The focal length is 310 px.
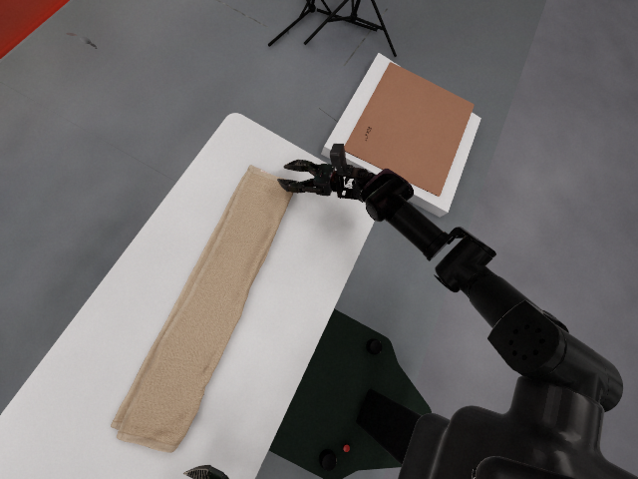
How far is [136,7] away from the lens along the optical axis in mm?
1983

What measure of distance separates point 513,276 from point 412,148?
41.92 inches

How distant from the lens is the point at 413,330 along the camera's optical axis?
1.788m

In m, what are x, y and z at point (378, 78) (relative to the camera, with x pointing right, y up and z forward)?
(0.402, 1.091, 2.102)

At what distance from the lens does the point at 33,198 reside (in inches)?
62.01

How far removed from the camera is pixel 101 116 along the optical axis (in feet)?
5.755

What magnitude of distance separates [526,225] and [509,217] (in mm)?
136

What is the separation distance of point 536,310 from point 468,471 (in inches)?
9.77

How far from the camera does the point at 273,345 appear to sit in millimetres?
875

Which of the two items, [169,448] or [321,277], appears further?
[321,277]

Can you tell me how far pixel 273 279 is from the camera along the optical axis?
0.923 meters

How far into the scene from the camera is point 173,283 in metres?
0.862

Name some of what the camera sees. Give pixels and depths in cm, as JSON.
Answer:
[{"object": "white box", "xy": [451, 185], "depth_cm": 199.1}, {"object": "light stand", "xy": [329, 19], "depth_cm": 207.8}, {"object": "brown panel", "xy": [422, 111], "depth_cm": 209.1}, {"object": "tan towel", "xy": [214, 277], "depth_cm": 88.0}]

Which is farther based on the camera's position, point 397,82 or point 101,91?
point 397,82

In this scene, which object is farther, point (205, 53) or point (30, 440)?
point (205, 53)

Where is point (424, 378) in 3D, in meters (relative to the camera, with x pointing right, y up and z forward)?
(0.586, -0.775, 1.728)

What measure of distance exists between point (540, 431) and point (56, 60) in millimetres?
2604

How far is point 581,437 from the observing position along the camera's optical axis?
381mm
